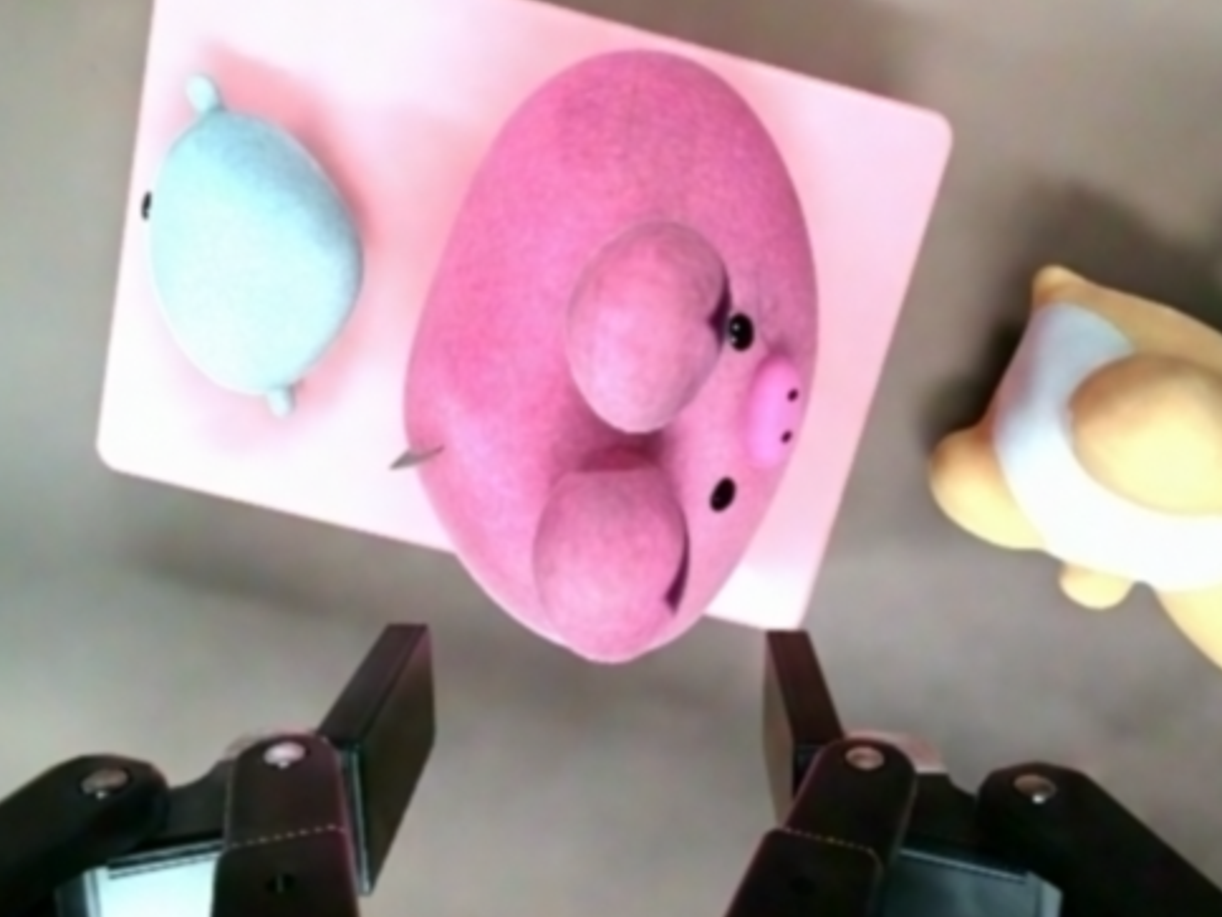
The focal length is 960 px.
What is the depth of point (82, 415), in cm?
49.4
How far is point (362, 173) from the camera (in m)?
0.368
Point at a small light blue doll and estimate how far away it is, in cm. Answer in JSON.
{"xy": [263, 296], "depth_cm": 31.9}
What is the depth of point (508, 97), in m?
0.362
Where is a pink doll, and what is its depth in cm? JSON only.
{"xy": [581, 486], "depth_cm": 21.0}
